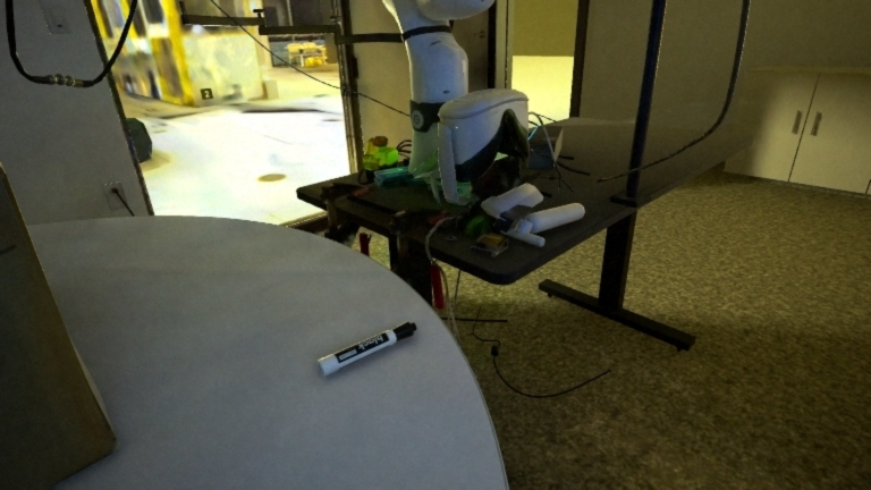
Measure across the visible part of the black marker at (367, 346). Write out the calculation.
Real size: about 9.2 cm
Opposite edges: (318, 369), (394, 334)
Size in pixels = sqrt((394 - 318)^2 + (369 - 334)^2) = 84 px
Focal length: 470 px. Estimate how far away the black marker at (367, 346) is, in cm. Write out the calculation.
Depth = focal length * real size / size in pixels = 470 * 9.2 / 84 = 51.5 cm
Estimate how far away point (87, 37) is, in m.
1.829
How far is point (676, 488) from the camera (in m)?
1.161
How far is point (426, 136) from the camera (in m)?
0.892
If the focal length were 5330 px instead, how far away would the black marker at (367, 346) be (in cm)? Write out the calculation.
Depth = focal length * real size / size in pixels = 5330 * 9.2 / 84 = 583.8 cm
